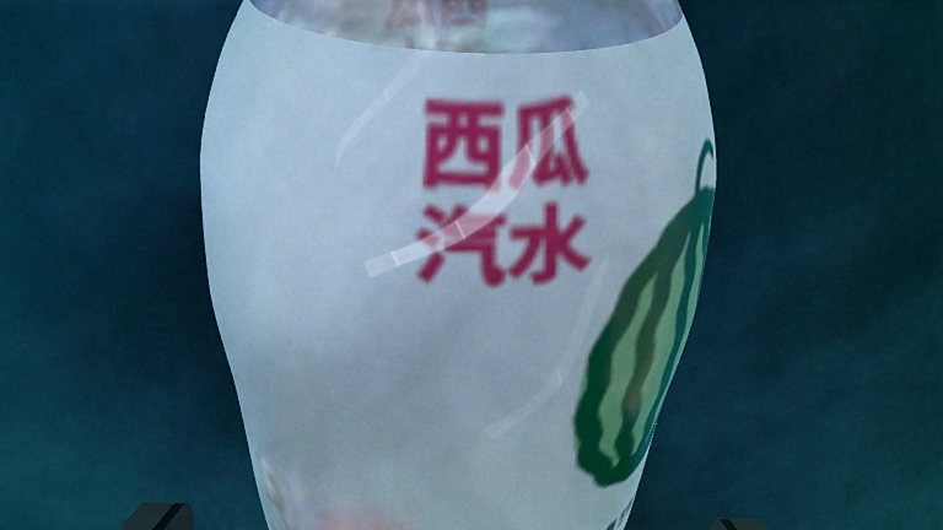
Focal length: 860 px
point (x=736, y=479) depth along approach from the gripper tips: 5.3 centimetres
left/right shift for point (x=736, y=479): right 6.6 centimetres
gripper-frame in-plane fingertip move to point (x=165, y=347): left 5.3 centimetres; up 3.2 centimetres
point (x=50, y=501) lateral position vs fingertips: left 8.0 centimetres
